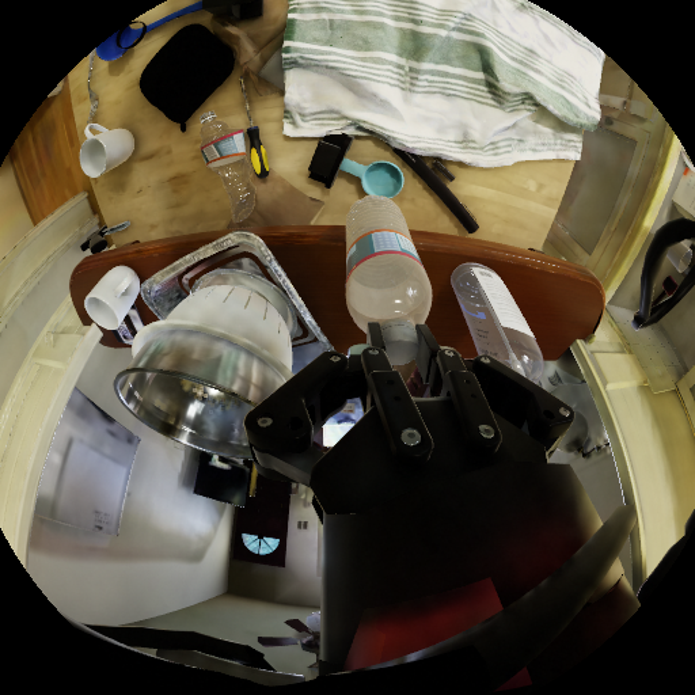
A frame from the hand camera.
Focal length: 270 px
gripper nearer the white colander at column 232, row 321 vs the foil tray at column 164, row 288: The white colander.
gripper nearer the clear pump bottle at column 493, row 315 vs the clear water bottle at column 384, row 272: The clear water bottle.
